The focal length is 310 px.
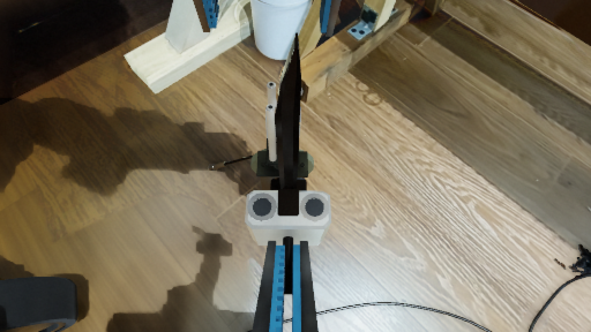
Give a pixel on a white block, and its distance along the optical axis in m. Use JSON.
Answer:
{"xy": [292, 206], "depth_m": 0.129}

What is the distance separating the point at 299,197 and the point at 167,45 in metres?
0.562

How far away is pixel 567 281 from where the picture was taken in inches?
18.24

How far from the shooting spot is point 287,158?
0.369ft

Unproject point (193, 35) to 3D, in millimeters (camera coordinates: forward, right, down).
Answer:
(563, -186, -238)

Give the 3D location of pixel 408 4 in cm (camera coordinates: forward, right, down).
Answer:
(63.9, 23.2, -33.4)

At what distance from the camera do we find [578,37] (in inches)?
27.12

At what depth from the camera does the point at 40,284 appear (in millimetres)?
317

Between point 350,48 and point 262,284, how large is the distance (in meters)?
0.544

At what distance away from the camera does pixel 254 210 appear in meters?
0.129

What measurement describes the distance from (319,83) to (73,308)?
1.562 feet

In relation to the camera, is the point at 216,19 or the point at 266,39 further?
the point at 266,39

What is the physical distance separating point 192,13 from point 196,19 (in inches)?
0.45

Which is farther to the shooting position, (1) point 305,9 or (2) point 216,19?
(1) point 305,9

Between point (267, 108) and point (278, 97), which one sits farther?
point (267, 108)

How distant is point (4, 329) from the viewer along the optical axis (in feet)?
0.927

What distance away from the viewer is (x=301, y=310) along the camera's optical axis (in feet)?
0.350

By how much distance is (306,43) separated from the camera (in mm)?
536
